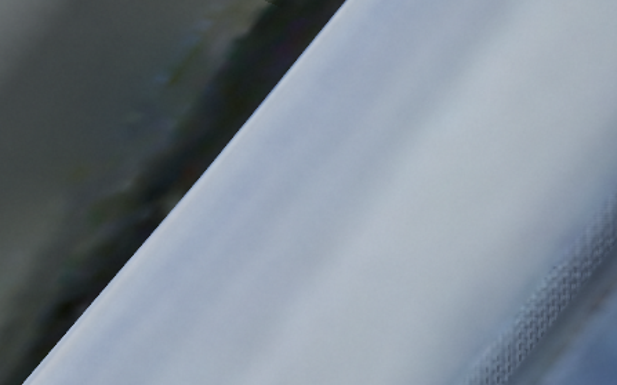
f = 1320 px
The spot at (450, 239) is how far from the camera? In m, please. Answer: 0.111 metres
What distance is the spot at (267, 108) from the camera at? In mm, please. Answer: 127 millimetres
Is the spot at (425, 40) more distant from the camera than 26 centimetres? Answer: no
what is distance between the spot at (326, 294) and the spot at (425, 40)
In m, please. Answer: 0.023 metres
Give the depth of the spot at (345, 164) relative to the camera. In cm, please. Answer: 11.1 centimetres
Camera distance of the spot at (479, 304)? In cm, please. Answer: 11.2 centimetres
